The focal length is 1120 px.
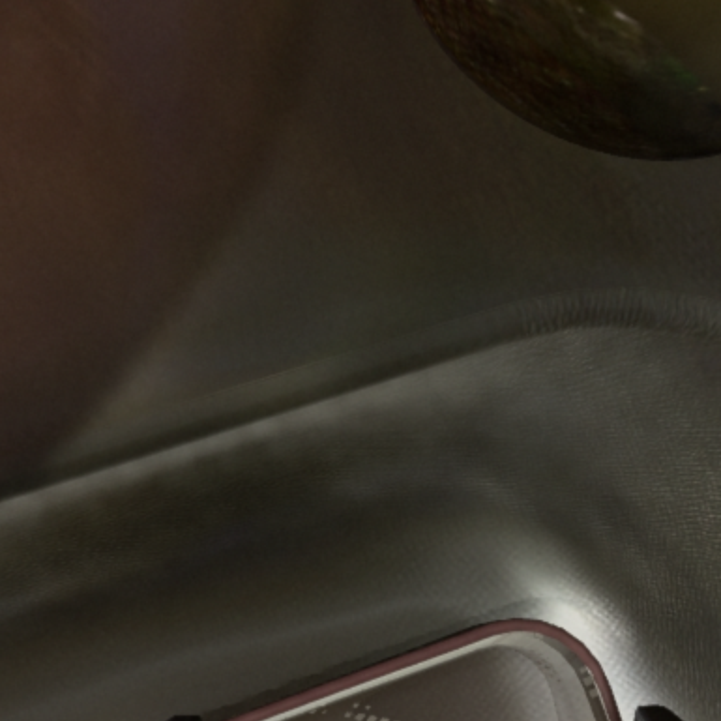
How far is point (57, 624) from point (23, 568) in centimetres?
5.0

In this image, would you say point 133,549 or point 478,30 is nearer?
point 478,30

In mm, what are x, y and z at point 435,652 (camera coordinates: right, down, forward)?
(18, 72, 272)

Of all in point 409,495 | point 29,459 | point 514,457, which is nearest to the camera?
point 29,459

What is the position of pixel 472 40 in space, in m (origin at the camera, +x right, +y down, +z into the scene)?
(0.017, -0.049, 0.176)

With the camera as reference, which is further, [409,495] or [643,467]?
[409,495]

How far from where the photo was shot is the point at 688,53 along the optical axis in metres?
0.15

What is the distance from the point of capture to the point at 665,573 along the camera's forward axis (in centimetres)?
27.6

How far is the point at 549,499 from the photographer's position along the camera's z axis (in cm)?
28.7

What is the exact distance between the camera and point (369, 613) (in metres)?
0.31

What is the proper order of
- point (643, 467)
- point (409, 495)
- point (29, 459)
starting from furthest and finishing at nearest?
point (409, 495) > point (643, 467) > point (29, 459)

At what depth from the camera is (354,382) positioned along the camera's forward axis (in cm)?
17.5

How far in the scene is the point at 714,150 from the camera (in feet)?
0.61

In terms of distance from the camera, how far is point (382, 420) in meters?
0.22

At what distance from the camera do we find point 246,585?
0.30m

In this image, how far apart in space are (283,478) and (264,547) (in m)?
0.05

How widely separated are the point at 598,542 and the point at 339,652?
77mm

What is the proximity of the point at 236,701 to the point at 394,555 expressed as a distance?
0.06 m

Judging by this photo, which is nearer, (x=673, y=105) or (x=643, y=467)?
(x=673, y=105)

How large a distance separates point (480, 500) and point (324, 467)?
6.7 centimetres

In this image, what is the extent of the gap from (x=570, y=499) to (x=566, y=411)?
55 mm

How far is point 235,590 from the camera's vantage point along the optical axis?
0.977ft

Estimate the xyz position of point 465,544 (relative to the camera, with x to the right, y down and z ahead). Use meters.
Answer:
(0.029, 0.051, 0.308)
